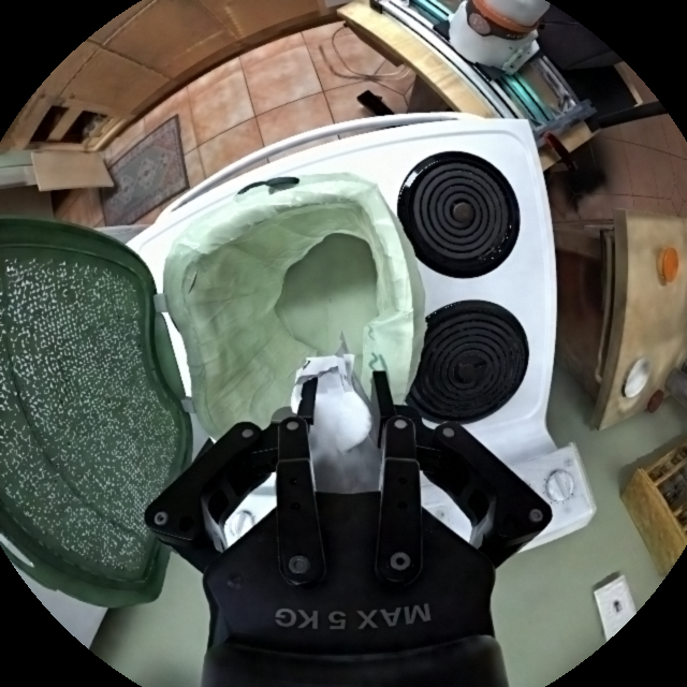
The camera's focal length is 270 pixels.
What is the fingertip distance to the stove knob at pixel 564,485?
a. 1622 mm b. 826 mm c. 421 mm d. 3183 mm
c
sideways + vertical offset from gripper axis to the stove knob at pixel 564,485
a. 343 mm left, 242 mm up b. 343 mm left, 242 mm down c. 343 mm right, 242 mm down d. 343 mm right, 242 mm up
c
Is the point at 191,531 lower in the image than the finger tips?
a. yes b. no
a
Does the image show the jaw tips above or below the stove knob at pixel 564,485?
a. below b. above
b
